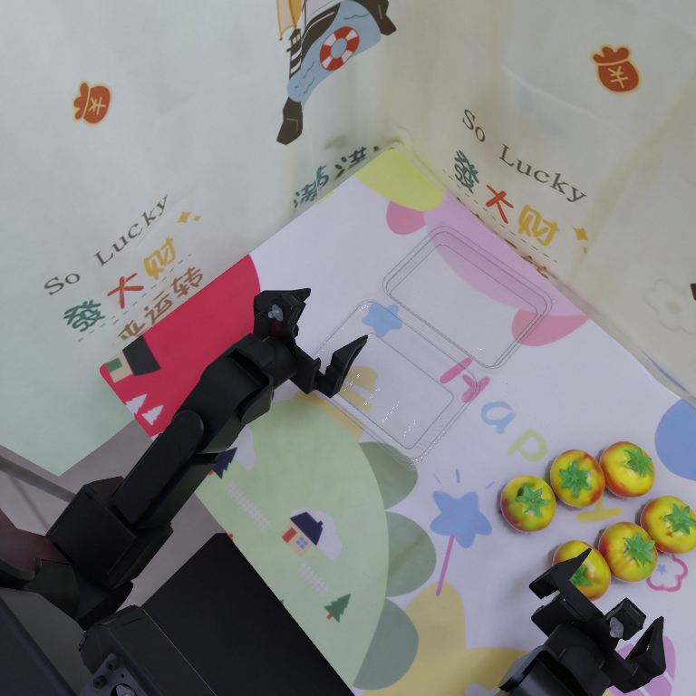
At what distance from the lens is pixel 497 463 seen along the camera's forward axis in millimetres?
1030

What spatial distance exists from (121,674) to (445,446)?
672 millimetres

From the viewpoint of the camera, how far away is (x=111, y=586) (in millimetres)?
858

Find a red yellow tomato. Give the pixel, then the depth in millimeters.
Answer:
(527, 507), 947 millimeters

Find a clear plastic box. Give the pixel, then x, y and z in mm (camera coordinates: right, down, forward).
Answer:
(379, 394), at (46, 68, 1075)

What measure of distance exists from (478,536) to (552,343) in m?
0.31

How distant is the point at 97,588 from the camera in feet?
2.84

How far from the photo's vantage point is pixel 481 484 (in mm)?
1020

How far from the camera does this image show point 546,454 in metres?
1.03

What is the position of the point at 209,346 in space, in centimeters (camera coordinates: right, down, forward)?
(-20.9, -0.2, 111.6)

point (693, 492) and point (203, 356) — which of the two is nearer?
point (693, 492)

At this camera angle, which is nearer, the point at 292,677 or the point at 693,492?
the point at 693,492

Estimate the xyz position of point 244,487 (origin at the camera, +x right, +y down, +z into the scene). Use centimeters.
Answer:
(-14.5, 19.5, 103.2)

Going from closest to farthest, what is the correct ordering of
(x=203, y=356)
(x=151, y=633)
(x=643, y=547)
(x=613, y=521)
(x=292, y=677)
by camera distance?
1. (x=151, y=633)
2. (x=643, y=547)
3. (x=613, y=521)
4. (x=203, y=356)
5. (x=292, y=677)

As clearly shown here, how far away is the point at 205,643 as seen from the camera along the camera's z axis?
141.0 cm

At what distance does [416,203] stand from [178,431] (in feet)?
1.89

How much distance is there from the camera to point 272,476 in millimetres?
1036

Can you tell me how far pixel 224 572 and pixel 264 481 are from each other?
1.681ft

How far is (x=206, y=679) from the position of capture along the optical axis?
1.39 meters
